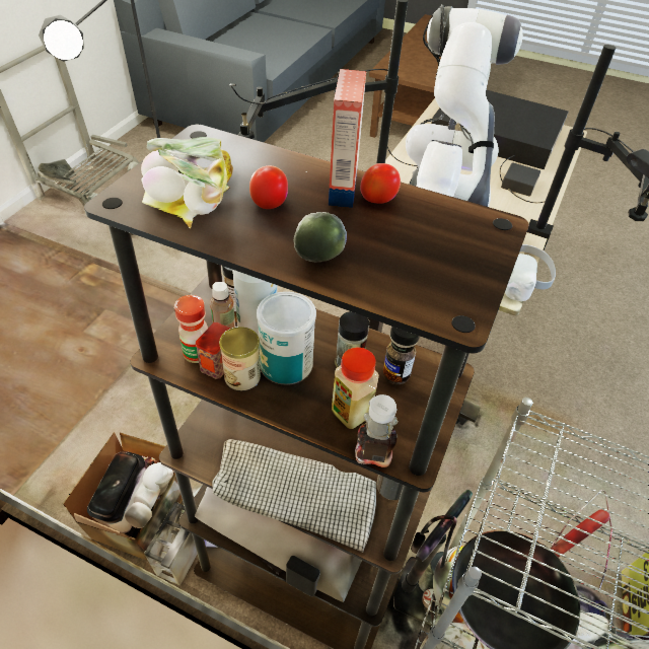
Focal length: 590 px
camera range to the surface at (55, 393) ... 2.4 meters
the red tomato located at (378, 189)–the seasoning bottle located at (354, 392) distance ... 0.3 meters
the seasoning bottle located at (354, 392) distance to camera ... 0.9 meters
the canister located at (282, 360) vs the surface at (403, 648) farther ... The surface at (403, 648)
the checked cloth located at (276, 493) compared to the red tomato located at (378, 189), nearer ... The red tomato
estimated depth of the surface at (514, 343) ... 2.6 meters
